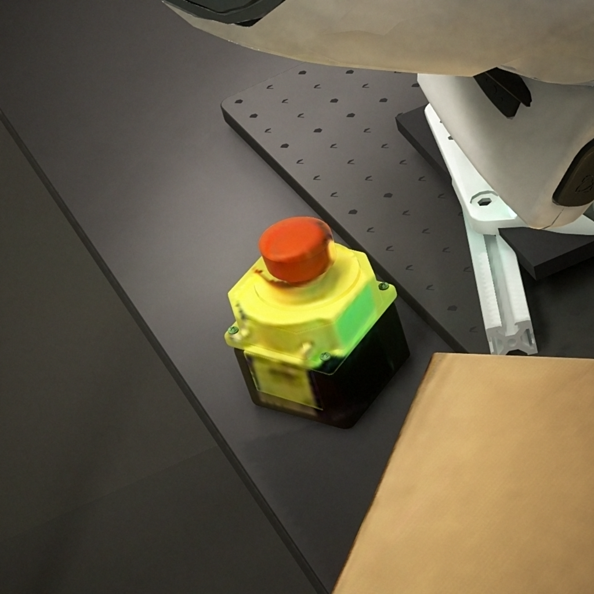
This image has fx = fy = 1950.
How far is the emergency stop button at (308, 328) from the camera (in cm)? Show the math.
Real size ≈ 10.8 cm
Endpoints: (252, 401), (366, 256)
Apparent size = √((366 - 252)² + (401 - 256)²) = 184 px
Depth = focal length · real size / apparent size = 1950 · 10.8 / 184 = 114.5 cm
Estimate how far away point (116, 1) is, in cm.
159.6
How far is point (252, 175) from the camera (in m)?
1.33
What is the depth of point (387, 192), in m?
1.24
